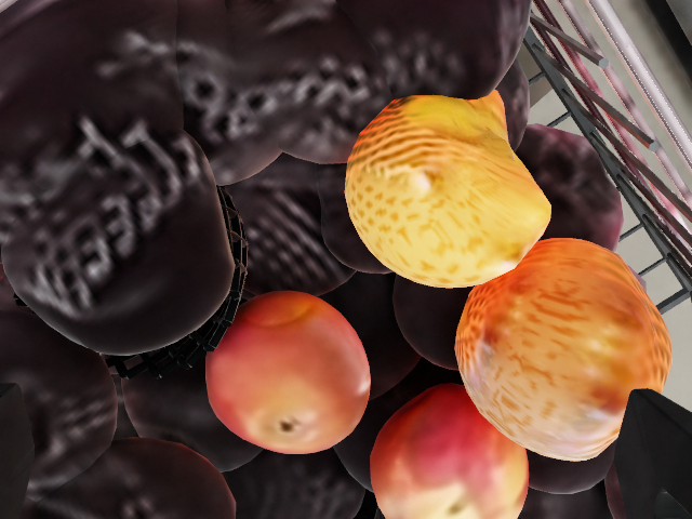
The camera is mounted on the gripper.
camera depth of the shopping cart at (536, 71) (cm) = 75.7
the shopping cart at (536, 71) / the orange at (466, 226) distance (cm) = 52.8
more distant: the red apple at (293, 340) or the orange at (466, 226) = red apple
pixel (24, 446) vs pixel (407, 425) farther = pixel (407, 425)
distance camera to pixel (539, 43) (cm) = 45.5
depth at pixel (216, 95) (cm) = 29.2
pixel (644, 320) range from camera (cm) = 29.5
